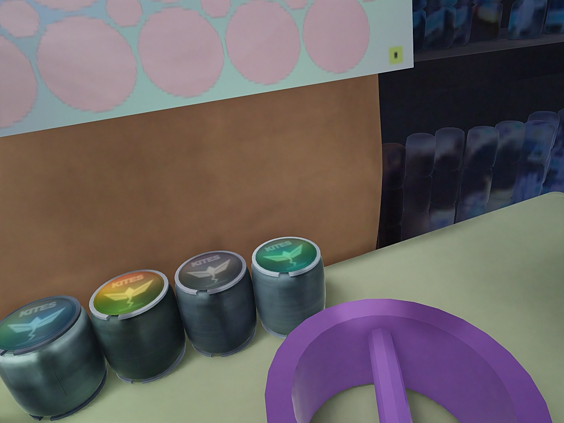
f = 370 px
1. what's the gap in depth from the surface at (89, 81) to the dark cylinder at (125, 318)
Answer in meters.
That's about 0.039 metres.
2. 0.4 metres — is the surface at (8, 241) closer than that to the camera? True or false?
True
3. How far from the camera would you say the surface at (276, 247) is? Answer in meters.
Somewhere near 0.304 metres.
